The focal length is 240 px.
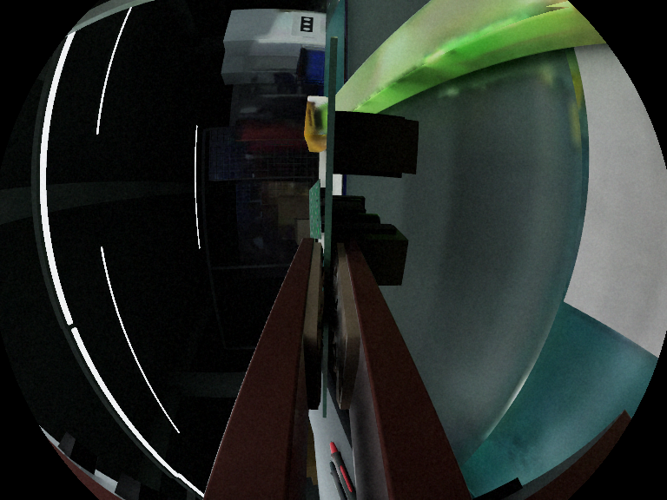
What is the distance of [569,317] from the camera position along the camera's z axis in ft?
0.240

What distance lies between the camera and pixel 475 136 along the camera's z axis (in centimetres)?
14.0

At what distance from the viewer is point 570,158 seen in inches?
2.85

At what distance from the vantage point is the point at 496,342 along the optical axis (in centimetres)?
13.1

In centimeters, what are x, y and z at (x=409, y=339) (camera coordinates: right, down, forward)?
(8.7, 10.3, 24.8)

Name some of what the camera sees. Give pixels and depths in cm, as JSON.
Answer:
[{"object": "red-tipped multimeter probe", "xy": [341, 469], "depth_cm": 18.6}]

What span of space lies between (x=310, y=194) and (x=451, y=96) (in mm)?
488

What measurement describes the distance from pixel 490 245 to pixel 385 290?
0.598 feet

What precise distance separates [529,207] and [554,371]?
0.316 feet

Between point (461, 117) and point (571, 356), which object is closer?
point (571, 356)

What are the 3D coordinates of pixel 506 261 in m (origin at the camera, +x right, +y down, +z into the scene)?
(0.114, 0.008, 0.126)

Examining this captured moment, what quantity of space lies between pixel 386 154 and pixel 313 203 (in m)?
0.510

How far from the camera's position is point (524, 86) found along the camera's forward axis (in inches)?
3.42

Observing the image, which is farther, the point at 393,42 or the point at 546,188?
the point at 393,42

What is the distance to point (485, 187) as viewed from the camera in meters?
0.140

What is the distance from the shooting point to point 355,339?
0.033 meters

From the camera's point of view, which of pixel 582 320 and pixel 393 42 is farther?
pixel 393 42

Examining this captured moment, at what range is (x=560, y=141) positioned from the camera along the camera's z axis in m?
0.076
